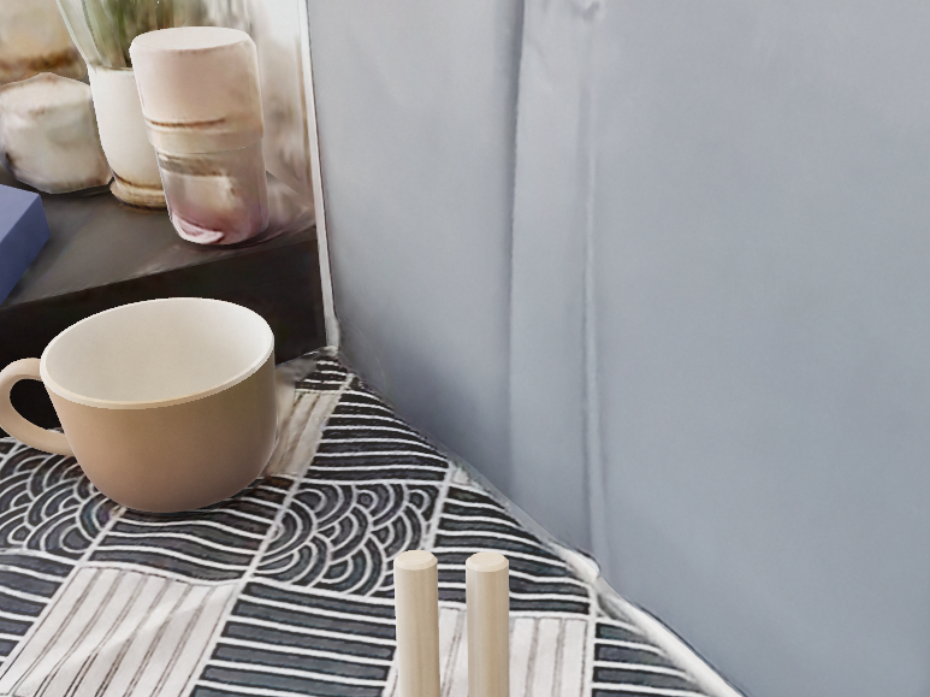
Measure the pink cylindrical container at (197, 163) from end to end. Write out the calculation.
Physical size ≈ 11.4 cm
Endpoints: (190, 26), (214, 244)
Size in pixels = √((214 − 190)² + (244 − 26)²) = 219 px
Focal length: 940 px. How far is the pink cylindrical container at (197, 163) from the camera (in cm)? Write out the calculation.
Depth = focal length × physical size / size in pixels = 940 × 11.4 / 219 = 48.9 cm
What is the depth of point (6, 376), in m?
0.43
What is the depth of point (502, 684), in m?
0.11
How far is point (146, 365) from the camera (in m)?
0.48
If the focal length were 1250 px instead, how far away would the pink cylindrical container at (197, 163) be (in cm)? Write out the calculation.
Depth = focal length × physical size / size in pixels = 1250 × 11.4 / 219 = 65.1 cm
